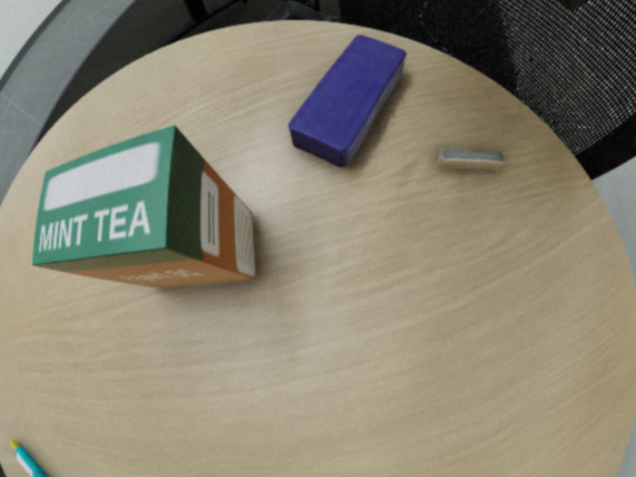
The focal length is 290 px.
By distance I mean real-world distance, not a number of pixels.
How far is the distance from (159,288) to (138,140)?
0.476ft

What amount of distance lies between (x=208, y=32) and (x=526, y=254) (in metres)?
0.405

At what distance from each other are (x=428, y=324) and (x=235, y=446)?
0.174 m

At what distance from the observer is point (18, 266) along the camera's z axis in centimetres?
22.9

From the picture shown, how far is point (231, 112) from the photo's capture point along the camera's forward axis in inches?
9.58

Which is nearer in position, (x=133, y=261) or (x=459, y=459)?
(x=133, y=261)

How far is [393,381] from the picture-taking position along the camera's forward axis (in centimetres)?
18.7

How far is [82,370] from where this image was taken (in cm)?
19.9

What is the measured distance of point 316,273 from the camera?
0.208m

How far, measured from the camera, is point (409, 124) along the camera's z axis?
0.752 feet

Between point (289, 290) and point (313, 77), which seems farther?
point (313, 77)

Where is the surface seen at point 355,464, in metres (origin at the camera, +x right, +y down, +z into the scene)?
(0.029, 0.169, 0.174)

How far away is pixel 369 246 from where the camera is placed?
0.209 metres

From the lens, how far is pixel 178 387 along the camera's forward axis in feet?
0.637

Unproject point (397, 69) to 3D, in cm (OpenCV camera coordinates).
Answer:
(6.6, -14.0, 21.1)

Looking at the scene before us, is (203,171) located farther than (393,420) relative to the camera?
No

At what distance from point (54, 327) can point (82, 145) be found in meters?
0.207

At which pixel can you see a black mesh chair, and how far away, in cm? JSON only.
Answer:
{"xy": [607, 149], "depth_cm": 18.3}

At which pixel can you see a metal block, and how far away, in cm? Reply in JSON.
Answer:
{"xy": [446, 158], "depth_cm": 20.4}
